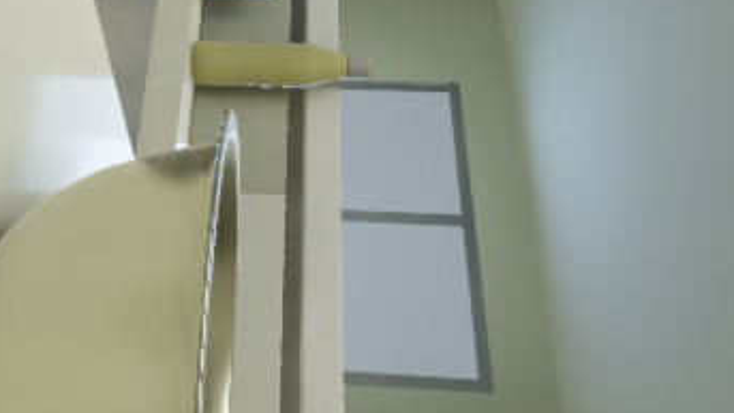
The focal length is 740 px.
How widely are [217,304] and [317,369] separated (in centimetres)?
38.9

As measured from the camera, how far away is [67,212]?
0.196m

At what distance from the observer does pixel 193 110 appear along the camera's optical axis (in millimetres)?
833

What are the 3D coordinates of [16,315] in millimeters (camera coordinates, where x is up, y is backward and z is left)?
(-28, -175, 89)

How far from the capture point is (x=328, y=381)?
0.698 metres

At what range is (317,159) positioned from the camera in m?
0.812

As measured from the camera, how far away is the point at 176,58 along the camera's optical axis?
0.756 meters

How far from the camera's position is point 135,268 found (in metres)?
0.175

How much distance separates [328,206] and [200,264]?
614mm

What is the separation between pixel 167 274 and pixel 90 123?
0.212 m

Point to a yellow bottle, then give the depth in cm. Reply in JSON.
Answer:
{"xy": [219, 65], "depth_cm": 80.4}

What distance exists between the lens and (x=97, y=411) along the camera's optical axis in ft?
0.529

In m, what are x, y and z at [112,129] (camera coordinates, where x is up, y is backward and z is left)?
(0.044, -0.407, 0.146)

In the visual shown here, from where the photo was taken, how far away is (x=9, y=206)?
24.1 centimetres

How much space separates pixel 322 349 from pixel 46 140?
1.536ft
